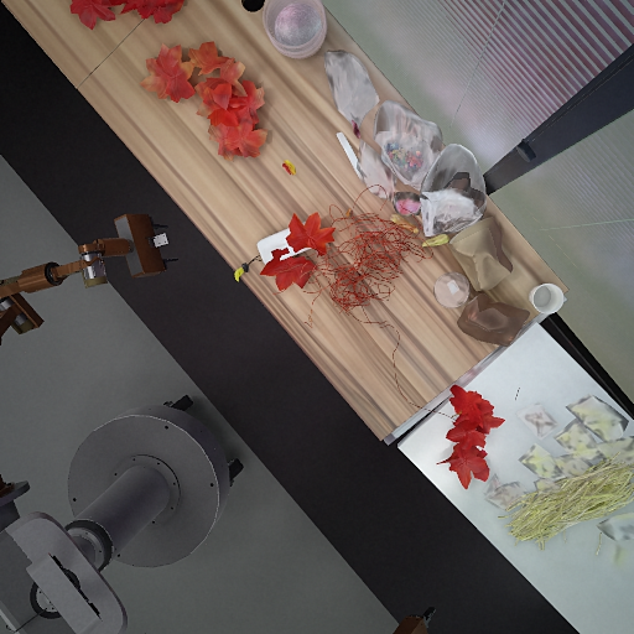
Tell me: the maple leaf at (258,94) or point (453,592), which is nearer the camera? maple leaf at (258,94)
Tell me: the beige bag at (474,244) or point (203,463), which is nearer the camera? beige bag at (474,244)
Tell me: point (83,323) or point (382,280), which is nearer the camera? point (382,280)
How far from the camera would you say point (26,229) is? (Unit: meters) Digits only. 2.48
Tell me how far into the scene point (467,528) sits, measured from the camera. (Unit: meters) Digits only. 2.39
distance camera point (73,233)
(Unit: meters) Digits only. 2.46
